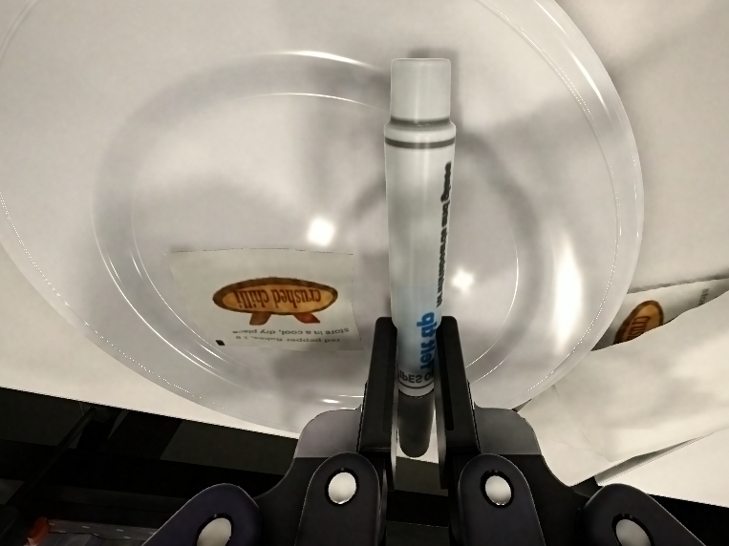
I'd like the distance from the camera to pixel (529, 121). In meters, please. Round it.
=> About 0.06 meters.
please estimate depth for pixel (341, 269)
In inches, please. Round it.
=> It's 4 inches away.
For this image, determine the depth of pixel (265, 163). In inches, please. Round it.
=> About 3 inches from the camera.
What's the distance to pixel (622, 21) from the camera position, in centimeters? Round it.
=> The depth is 5 centimeters.
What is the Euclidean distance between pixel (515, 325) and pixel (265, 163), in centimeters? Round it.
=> Around 10 centimeters.
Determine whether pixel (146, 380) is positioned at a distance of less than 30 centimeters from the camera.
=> Yep.
